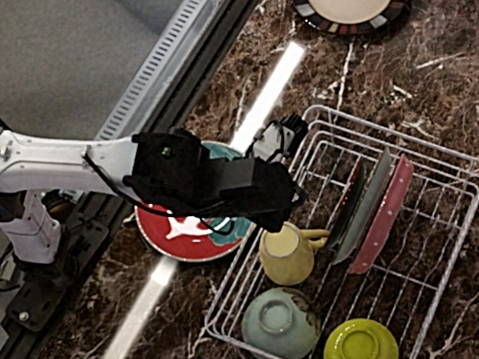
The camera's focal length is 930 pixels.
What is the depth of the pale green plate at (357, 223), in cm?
138.3
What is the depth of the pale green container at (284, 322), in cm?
141.9
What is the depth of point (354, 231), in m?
1.33
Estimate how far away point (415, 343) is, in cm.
140.7
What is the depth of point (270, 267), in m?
1.39
